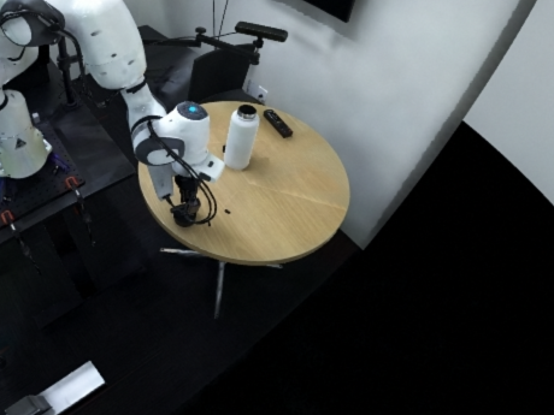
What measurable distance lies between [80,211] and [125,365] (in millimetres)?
779

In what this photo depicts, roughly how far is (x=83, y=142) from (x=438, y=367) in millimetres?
1975

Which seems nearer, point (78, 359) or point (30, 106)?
point (30, 106)

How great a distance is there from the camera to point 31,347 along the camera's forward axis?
1.208 meters

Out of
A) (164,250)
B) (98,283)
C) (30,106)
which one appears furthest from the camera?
(164,250)

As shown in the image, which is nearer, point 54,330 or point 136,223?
point 54,330

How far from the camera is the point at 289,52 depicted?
5.535ft

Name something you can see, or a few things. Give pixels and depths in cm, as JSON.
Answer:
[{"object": "dark grey whiteboard eraser", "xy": [23, 407], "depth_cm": 35.7}, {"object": "white water bottle", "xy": [242, 135], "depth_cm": 108.6}, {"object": "black robot table", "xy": [92, 166], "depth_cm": 96.2}]

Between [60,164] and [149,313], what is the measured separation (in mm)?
850

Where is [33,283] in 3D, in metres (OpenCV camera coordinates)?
(-1.175, 0.358, 1.384)

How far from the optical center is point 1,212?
77.3 cm

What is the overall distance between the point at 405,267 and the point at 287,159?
1154 millimetres

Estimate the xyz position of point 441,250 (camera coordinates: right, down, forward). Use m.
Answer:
(1.107, 0.279, 2.178)

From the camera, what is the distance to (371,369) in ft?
5.142

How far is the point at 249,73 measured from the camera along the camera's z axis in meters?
1.957

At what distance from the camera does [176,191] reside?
1.091 metres

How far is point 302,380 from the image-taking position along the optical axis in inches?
57.59

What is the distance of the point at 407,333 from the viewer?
5.703 ft
